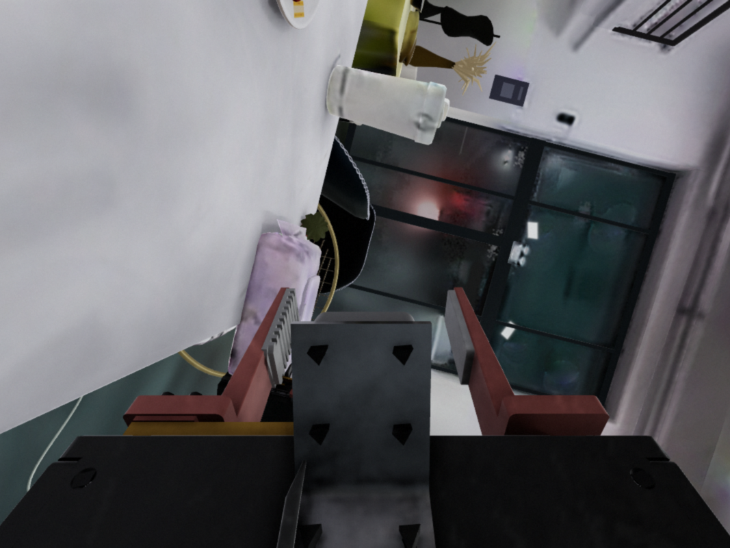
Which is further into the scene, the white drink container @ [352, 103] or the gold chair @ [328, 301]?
Farther: the gold chair
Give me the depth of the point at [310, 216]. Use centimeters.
53.2 cm, roughly.
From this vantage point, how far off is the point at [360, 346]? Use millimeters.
I'd estimate 68 mm.
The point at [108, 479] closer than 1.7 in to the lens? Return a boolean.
False
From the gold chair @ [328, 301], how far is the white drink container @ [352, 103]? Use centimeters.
I'd say 75.1 cm.
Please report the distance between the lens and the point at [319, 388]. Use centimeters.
The depth is 6.9 cm.
